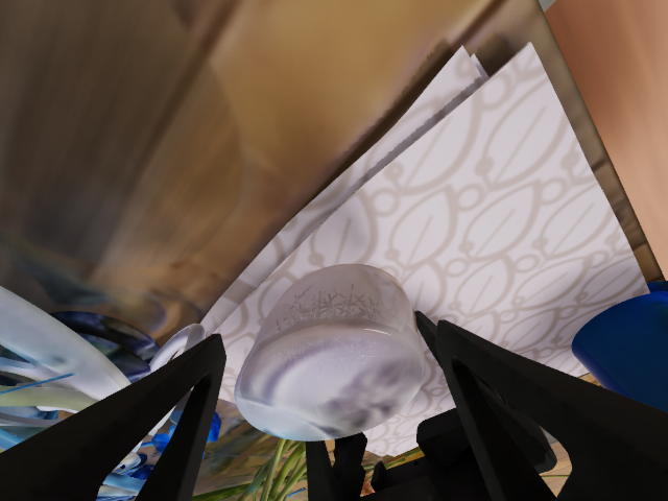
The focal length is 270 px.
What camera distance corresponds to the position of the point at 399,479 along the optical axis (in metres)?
0.188

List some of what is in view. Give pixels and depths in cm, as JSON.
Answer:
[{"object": "patterned paper sheet", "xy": [448, 89], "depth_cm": 10.8}]

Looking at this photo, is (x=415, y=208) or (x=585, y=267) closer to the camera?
(x=415, y=208)

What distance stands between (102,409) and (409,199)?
0.126 m

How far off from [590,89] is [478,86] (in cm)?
97.4

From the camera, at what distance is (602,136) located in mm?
816

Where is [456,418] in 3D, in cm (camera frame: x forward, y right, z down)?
(17.6, 7.9, 10.8)

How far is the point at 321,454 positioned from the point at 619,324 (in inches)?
8.11

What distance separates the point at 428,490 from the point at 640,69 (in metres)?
1.132

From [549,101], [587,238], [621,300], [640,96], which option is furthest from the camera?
[640,96]

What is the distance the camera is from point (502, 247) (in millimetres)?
150

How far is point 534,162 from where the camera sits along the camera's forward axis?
0.403 ft

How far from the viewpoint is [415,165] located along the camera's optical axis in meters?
0.120

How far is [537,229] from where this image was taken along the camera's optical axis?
144 millimetres

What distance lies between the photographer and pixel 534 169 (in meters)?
0.125

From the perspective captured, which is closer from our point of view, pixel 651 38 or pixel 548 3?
pixel 548 3

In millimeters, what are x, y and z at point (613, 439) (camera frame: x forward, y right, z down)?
(47, 48, 33)

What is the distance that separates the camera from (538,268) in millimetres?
160
